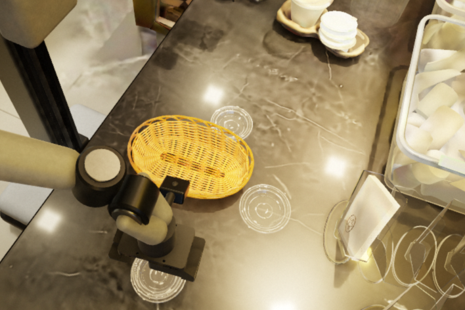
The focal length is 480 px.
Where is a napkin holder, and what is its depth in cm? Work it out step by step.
Pixel: (337, 245)
Endpoints: (331, 262), (387, 179)
Apparent span = sqrt((387 - 331)^2 + (262 - 179)^2) = 100 px
Physical span ≈ 16.9 cm
Distance = focal length * physical span / apparent span = 480 * 16.9 / 100 = 81.1 cm
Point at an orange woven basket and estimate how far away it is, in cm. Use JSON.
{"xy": [148, 163], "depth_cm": 91.2}
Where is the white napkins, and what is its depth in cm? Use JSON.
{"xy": [369, 214], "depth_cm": 75.0}
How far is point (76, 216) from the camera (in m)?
0.853
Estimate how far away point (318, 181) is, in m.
0.897
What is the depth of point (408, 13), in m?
1.171
